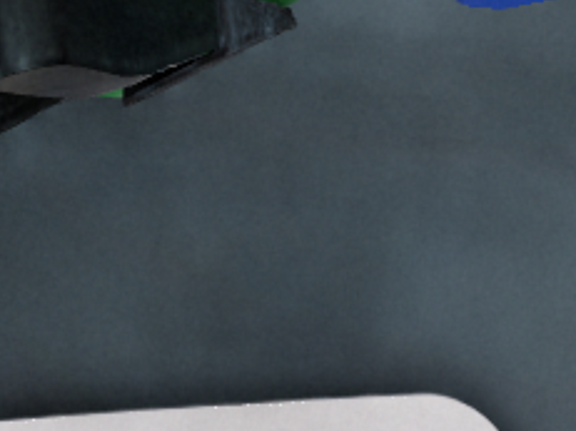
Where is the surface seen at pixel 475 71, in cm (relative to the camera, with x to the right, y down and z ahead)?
(4.6, -3.7, 26.7)

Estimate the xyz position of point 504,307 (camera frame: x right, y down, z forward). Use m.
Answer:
(0.055, 0.024, 0.270)

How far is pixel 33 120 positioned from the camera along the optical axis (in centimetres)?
26.7

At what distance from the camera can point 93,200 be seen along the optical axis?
0.881 ft

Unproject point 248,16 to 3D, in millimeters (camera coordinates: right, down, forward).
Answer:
(-7, -31, 159)

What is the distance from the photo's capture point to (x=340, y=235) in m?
0.269

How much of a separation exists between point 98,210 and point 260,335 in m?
0.056

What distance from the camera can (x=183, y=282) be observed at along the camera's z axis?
270 mm

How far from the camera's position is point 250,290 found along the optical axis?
0.270m

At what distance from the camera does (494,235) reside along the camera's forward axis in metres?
0.269

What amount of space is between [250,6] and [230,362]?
133 millimetres

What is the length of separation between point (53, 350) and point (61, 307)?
1.2cm

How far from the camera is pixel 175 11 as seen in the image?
0.447ft

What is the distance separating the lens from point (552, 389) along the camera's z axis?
27.2cm

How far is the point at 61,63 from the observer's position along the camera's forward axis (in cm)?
10.7
